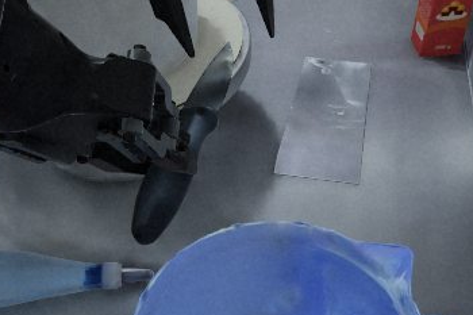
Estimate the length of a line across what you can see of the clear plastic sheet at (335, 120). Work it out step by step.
Actual size: about 8.7 cm
Edge pixels: (289, 114), (365, 124)
Apparent size = sqrt((365 - 289)^2 + (124 - 114)^2) = 77 px
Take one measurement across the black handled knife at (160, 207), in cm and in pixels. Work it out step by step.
Actual size: about 2.5 cm
Edge pixels: (135, 199), (176, 213)
Apparent size = sqrt((176 - 135)^2 + (213 - 199)^2) = 43 px
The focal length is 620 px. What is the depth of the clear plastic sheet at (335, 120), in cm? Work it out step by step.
Depth = focal length * actual size / apparent size = 620 * 8.7 / 77 = 70.1 cm
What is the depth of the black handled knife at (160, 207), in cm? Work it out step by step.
Depth = focal length * actual size / apparent size = 620 * 2.5 / 43 = 36.0 cm
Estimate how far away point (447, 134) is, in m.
0.698
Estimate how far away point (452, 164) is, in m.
0.665
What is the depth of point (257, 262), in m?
0.506
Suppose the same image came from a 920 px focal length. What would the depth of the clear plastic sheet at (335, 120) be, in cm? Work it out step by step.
Depth = focal length * actual size / apparent size = 920 * 8.7 / 77 = 103.9 cm
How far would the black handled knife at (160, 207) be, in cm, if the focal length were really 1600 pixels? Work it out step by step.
Depth = focal length * actual size / apparent size = 1600 * 2.5 / 43 = 93.0 cm
